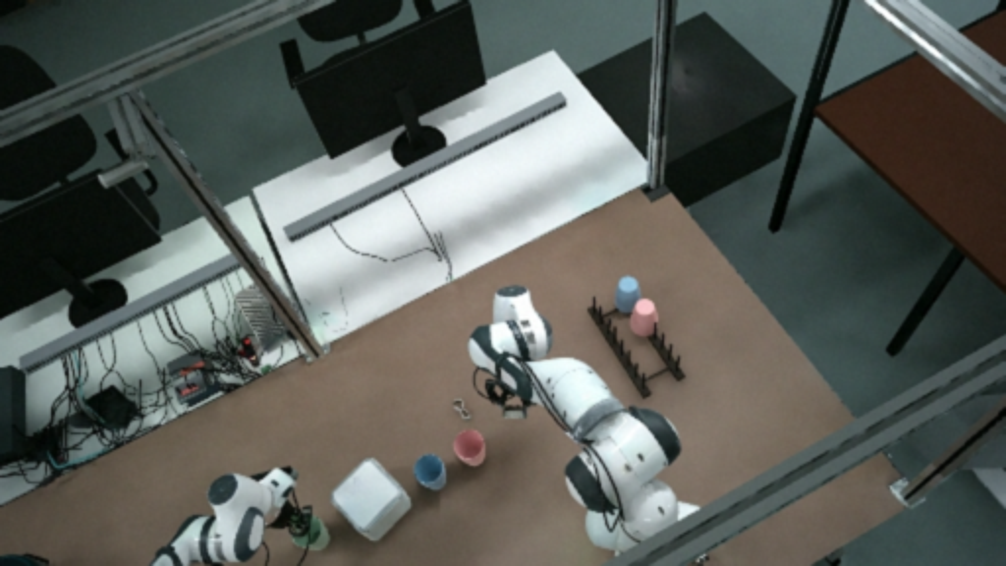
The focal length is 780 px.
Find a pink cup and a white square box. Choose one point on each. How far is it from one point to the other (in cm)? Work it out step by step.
Pink cup: at (649, 315), depth ~ 218.3 cm
White square box: at (356, 498), depth ~ 201.3 cm
Gap in the image plane ~ 91.2 cm
Depth gap = 218.3 - 201.3 = 17.0 cm
Total distance = sqrt(gap in the image plane**2 + depth gap**2) = sqrt(91.2**2 + 17.0**2) = 92.8 cm
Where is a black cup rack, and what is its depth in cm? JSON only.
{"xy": [669, 360], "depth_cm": 221.2}
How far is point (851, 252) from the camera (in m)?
3.175
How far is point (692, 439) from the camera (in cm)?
210.6
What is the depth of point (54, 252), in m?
2.366
